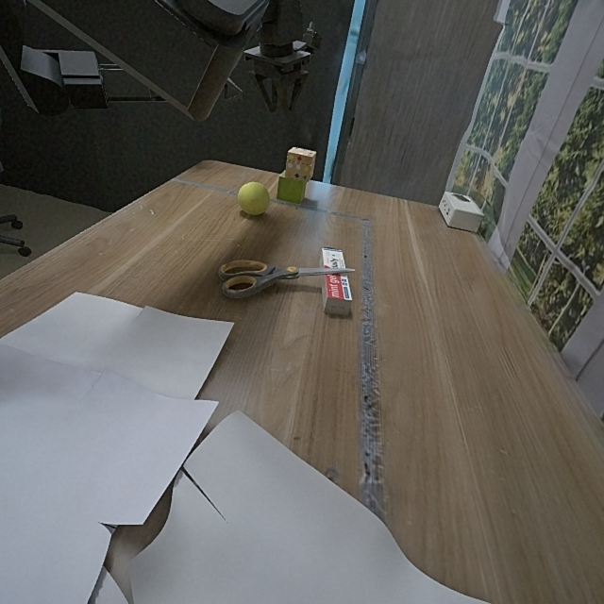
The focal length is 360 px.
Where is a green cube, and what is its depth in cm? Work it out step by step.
Pixel: (297, 191)
Endpoints: (278, 184), (305, 190)
Apparent span = √((305 - 278)² + (190 - 184)²) = 28 px
Real span ≈ 6.5 cm
Distance = focal length × real span / apparent span = 360 × 6.5 / 28 = 83.6 cm
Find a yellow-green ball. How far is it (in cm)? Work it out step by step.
Pixel: (248, 194)
Endpoints: (237, 198), (269, 198)
Apparent span = 269 - 237 = 32 px
Real span ≈ 6.3 cm
Distance = focal length × real span / apparent span = 360 × 6.3 / 32 = 70.9 cm
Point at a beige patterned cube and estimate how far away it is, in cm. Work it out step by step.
Pixel: (297, 165)
Endpoints: (297, 179), (303, 149)
Apparent span = √((303 - 297)² + (179 - 149)²) = 31 px
Real span ≈ 6.6 cm
Distance = focal length × real span / apparent span = 360 × 6.6 / 31 = 76.6 cm
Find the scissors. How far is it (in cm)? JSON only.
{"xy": [267, 272], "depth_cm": 52.1}
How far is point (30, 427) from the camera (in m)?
0.290
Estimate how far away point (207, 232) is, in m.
0.641
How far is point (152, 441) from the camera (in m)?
0.295
